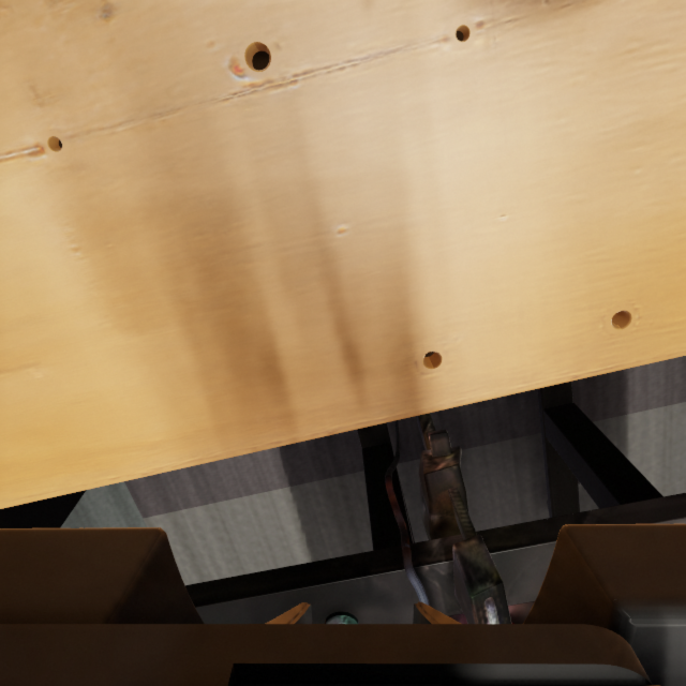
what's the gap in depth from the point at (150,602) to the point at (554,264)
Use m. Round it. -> by 0.15 metres
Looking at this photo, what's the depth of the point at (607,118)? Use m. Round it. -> It's 0.18 metres away.
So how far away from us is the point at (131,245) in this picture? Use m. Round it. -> 0.19 metres, roughly.
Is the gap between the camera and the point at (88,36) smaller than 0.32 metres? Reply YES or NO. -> YES.
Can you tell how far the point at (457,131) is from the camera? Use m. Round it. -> 0.18 metres or so.
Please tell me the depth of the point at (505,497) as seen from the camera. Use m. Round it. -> Around 1.32 metres.
